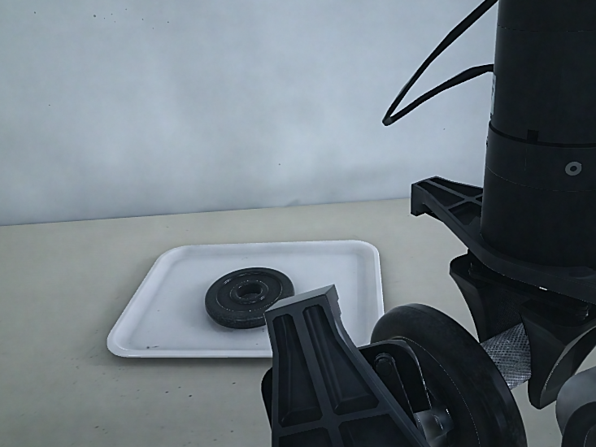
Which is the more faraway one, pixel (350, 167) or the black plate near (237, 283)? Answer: pixel (350, 167)
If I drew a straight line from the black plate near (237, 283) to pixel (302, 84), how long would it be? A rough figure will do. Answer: 28 centimetres
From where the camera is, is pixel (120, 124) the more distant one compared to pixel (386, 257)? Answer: yes
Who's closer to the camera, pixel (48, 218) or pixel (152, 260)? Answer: pixel (152, 260)
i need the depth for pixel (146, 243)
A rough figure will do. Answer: 67 centimetres
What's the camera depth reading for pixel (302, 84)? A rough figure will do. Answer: 65 centimetres
